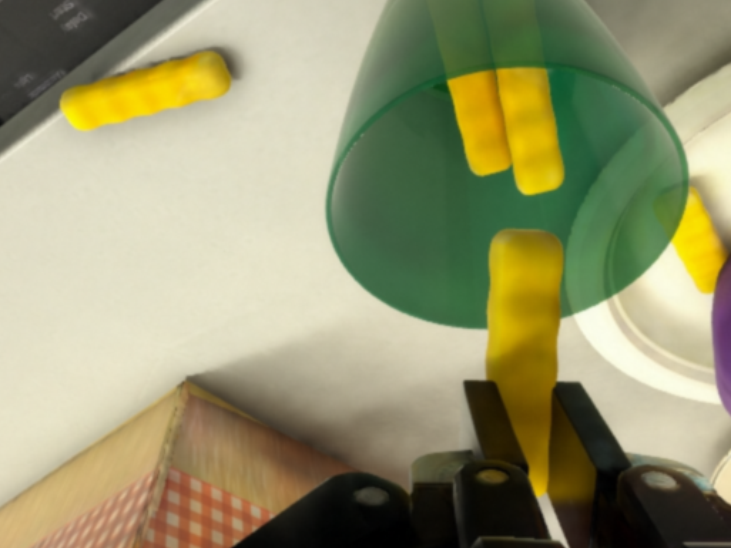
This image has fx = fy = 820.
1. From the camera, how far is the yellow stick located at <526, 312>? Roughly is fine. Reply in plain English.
The camera is separated from the yellow stick located at <526, 312> by 16 cm.
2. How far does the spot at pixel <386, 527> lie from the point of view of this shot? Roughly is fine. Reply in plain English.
The camera is separated from the spot at pixel <386, 527> by 11 cm.
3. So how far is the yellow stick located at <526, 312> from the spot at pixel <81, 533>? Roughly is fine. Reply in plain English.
The actual distance between the yellow stick located at <526, 312> and the spot at pixel <81, 533> is close to 26 cm.
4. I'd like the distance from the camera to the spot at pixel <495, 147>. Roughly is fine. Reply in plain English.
In this image, the depth of the spot at pixel <495, 147> is roughly 23 cm.
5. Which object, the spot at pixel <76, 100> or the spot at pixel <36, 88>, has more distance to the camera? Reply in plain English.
Of the spot at pixel <76, 100> and the spot at pixel <36, 88>, the one sitting further away is the spot at pixel <36, 88>.
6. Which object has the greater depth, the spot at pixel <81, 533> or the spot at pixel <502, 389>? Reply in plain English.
Between the spot at pixel <81, 533> and the spot at pixel <502, 389>, the one lying at greater depth is the spot at pixel <81, 533>.
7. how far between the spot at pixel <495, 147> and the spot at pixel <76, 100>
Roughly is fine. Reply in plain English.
The straight-line distance between the spot at pixel <495, 147> and the spot at pixel <76, 100> is 13 cm.
